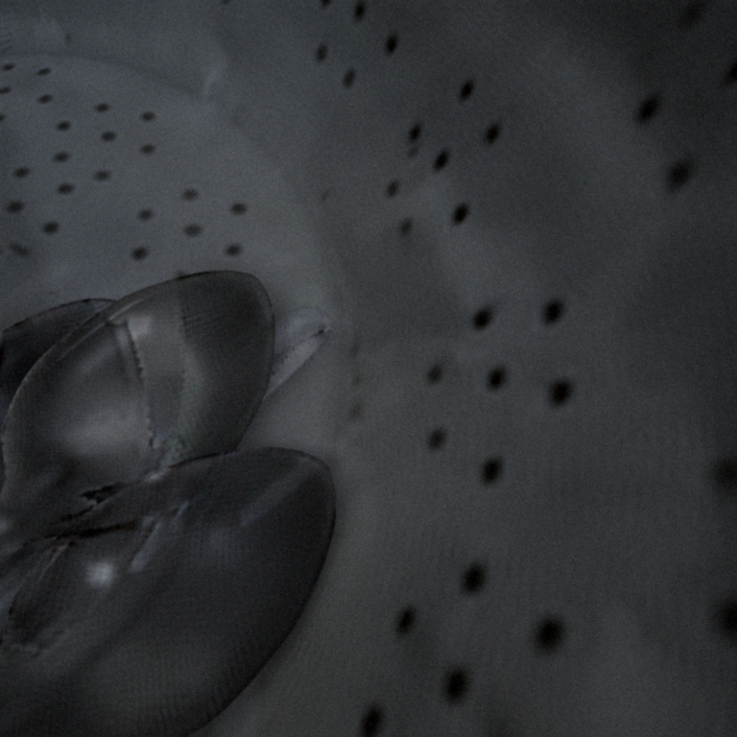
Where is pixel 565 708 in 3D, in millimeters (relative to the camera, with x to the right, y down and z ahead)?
(20, 35, 61)

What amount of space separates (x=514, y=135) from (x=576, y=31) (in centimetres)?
2.0

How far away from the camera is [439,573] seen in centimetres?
8.9

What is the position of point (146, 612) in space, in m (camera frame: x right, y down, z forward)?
(-0.041, 0.045, 0.108)

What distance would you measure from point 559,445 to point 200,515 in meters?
0.07

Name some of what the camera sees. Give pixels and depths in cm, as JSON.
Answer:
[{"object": "metal spoon", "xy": [139, 602], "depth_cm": 10.8}]

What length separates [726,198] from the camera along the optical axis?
0.07 m

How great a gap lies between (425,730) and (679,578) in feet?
0.12

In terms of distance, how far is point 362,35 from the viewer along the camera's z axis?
0.511ft

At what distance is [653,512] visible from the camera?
6.6cm

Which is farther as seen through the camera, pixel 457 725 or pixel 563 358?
pixel 563 358

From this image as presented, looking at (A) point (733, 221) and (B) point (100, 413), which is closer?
(A) point (733, 221)

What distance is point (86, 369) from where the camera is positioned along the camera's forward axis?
12.5 centimetres

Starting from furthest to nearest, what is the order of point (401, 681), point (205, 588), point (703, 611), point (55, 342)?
point (55, 342), point (205, 588), point (401, 681), point (703, 611)

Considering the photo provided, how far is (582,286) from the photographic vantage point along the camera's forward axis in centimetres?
9.3

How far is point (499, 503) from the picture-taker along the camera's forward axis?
0.286 ft

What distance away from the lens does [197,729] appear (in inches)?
3.75
